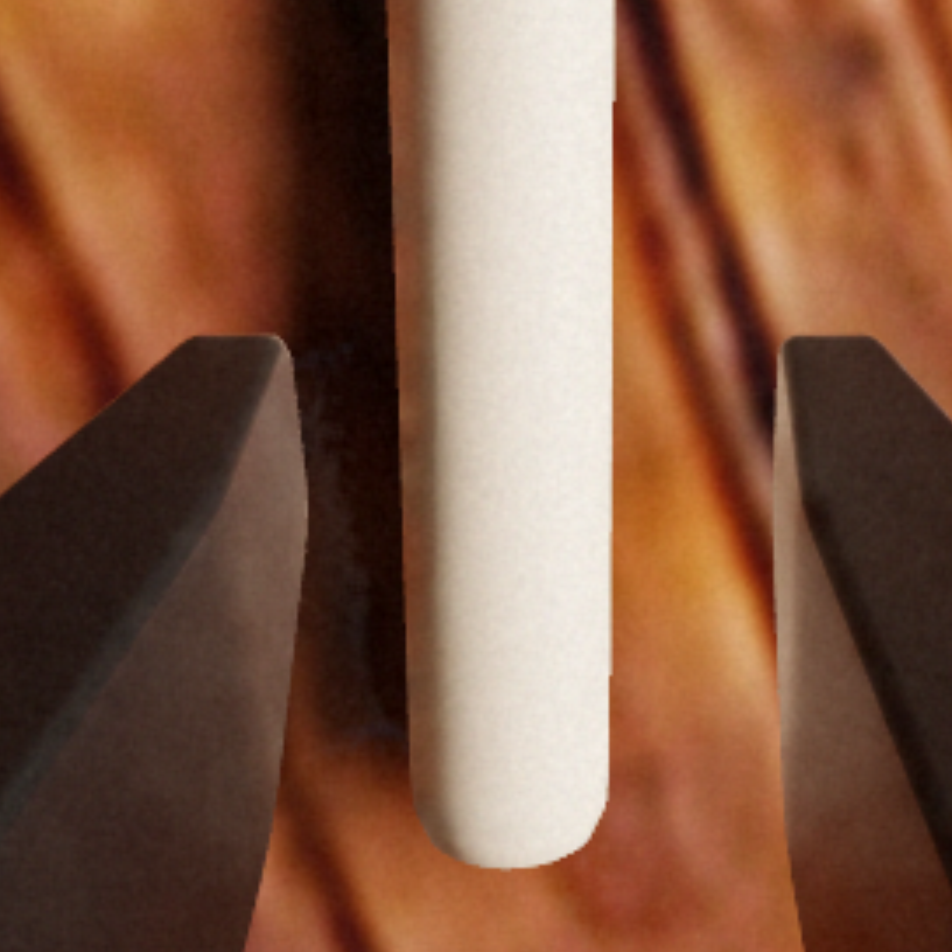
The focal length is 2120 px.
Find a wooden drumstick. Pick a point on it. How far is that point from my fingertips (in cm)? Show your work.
Where the fingertips would meet: at (540, 435), depth ~ 9.3 cm
Wooden drumstick: at (474, 257), depth ~ 13.4 cm
Forward = object depth - fingertip depth = 13.4 - 9.3 = 4.1 cm
Right of the fingertips ~ -0.7 cm
Down from the fingertips ~ -0.8 cm
Distance = sqrt(forward**2 + right**2 + down**2) = sqrt(4.1**2 + (-0.7)**2 + (-0.8)**2) = 4.2 cm
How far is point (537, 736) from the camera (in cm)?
14.4
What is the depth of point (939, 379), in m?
0.165
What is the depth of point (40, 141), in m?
0.141
